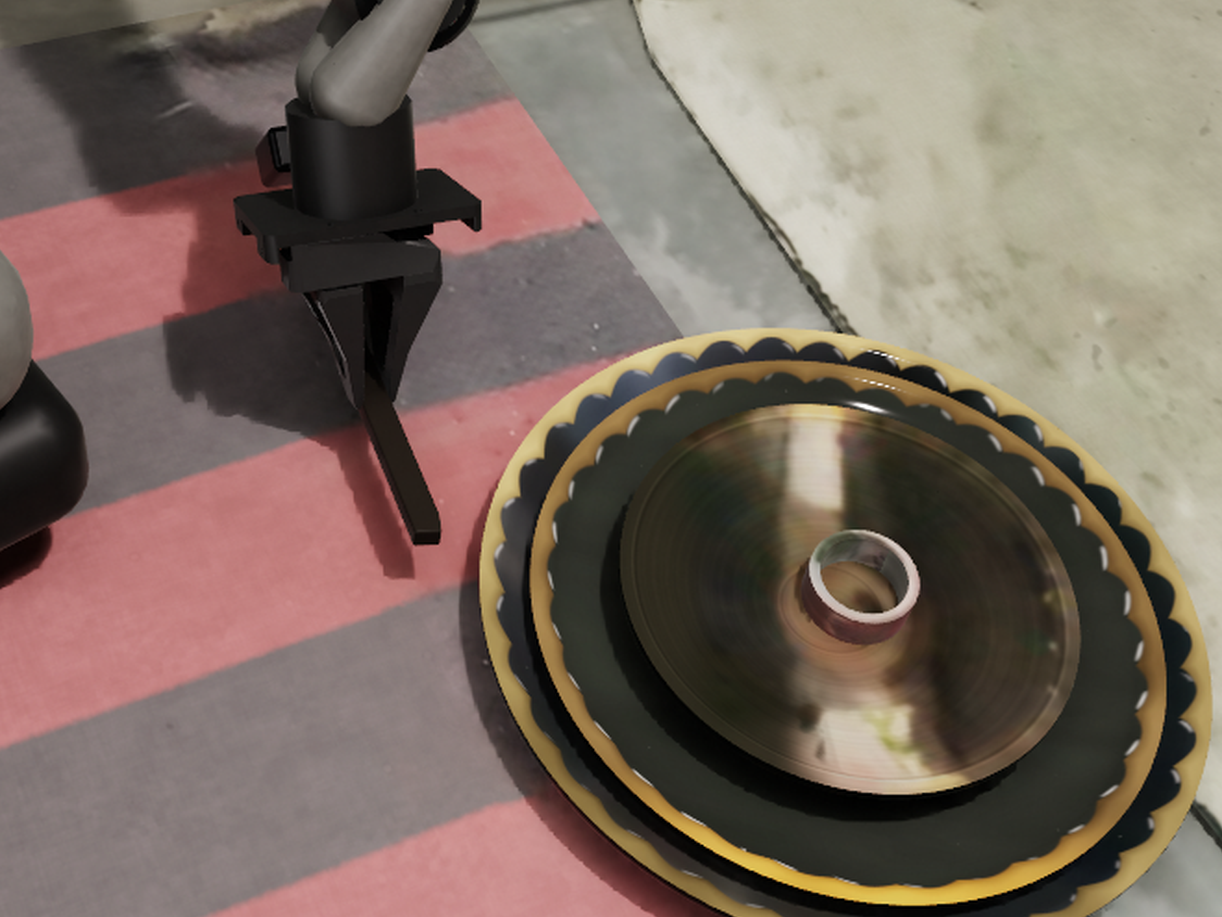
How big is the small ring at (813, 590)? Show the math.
Actual size ≈ 5.2 cm
Edges: (809, 562), (910, 612)
Apparent size = √((910 − 809)² + (612 − 562)²) = 113 px
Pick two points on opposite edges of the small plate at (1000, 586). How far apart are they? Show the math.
Actual size ≈ 21.5 cm
Edges: (634, 494), (1063, 709)
Apparent size = √((1063 − 634)² + (709 − 494)²) = 480 px
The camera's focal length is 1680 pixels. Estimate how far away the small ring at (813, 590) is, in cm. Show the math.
Distance = focal length × actual size / apparent size = 1680 × 5.2 / 113 = 77.3 cm
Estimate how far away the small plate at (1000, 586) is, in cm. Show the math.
Distance = focal length × actual size / apparent size = 1680 × 21.5 / 480 = 75.2 cm
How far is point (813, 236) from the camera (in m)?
0.983
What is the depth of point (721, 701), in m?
0.736
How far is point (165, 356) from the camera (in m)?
0.871
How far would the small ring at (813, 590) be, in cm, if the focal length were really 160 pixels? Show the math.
Distance = focal length × actual size / apparent size = 160 × 5.2 / 113 = 7.4 cm
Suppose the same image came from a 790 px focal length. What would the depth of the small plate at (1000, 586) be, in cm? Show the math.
Distance = focal length × actual size / apparent size = 790 × 21.5 / 480 = 35.4 cm
